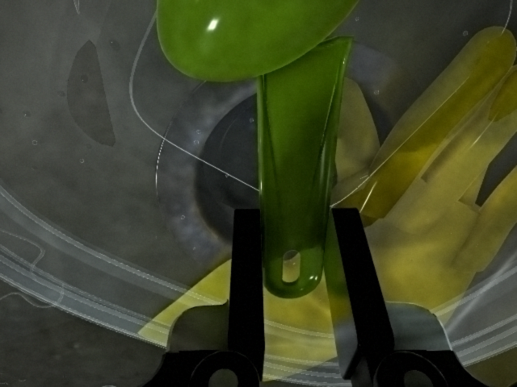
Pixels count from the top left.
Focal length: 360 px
### Give me the fingertip distance to the yellow rubber glove at 384,201.
1: 6 cm
2: 12 cm
1

